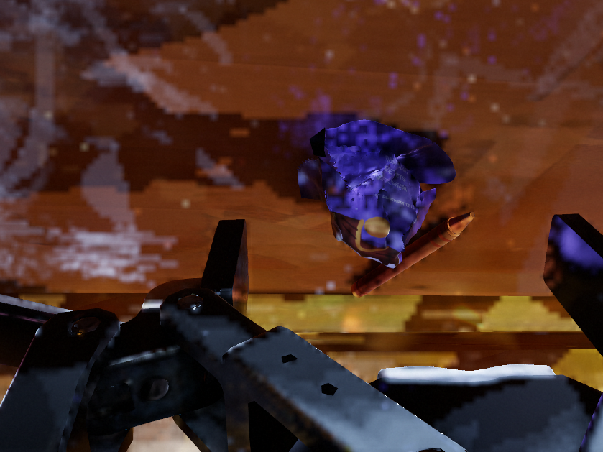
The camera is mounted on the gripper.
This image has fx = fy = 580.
The distance separating the crayon from the fingertips is 6.5 cm.
Measured from the fingertips, pixel (269, 211) is 6.6 cm away.
The depth of pixel (203, 217) is 22.6 cm.
